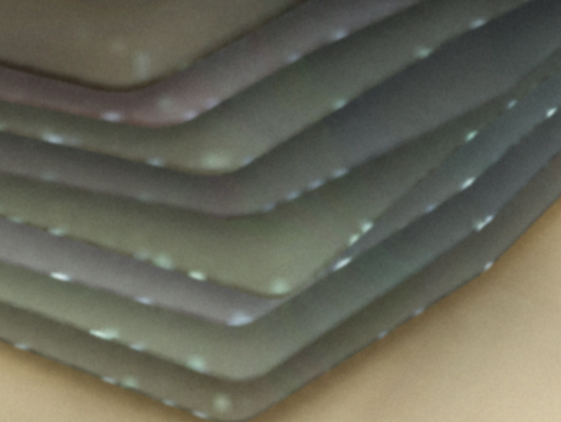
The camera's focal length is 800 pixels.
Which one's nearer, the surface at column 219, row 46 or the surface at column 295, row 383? It looks like the surface at column 219, row 46 is nearer.
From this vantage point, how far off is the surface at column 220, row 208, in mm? Its depth is about 130 mm.
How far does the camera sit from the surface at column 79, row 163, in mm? 142 mm.
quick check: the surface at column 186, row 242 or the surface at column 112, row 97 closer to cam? I'd say the surface at column 112, row 97.
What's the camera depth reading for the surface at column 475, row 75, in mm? I'd say 158 mm.
